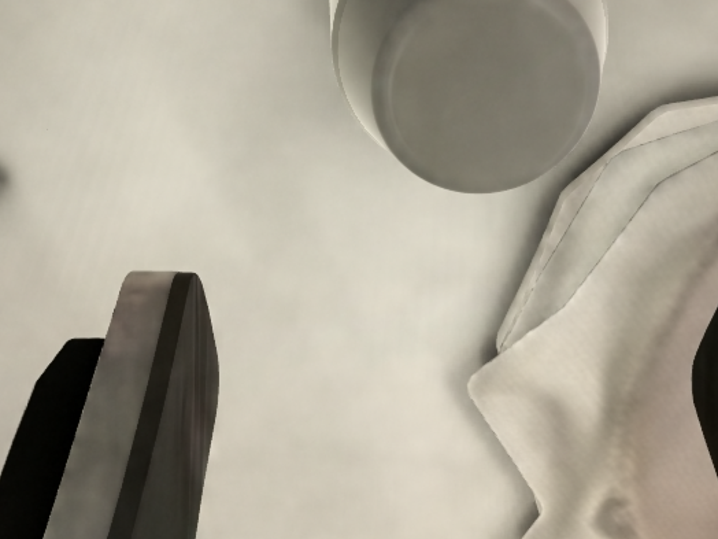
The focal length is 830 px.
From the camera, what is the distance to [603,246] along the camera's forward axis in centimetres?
18.0

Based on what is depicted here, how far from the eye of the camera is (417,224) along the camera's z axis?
0.187 m

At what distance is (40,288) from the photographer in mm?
198

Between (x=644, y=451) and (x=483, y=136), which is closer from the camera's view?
(x=483, y=136)

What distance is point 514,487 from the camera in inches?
9.01

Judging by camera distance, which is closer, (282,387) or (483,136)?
(483,136)

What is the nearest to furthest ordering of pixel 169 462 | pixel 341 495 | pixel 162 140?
pixel 169 462 → pixel 162 140 → pixel 341 495

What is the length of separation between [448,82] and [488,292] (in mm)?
105

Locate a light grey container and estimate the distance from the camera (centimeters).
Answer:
(440, 54), 9.6 centimeters

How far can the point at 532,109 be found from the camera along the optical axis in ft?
0.325

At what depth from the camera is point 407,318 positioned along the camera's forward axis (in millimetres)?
201

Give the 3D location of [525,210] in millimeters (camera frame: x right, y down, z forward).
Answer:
(37, -13, 185)

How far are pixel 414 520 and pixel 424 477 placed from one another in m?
0.016

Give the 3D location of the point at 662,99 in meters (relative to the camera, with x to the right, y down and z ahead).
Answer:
(0.064, -0.036, 0.172)

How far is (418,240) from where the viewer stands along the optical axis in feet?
0.622

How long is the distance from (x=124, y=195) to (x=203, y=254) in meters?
0.022

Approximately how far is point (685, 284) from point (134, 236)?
4.89 inches

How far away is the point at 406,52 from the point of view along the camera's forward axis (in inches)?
3.78
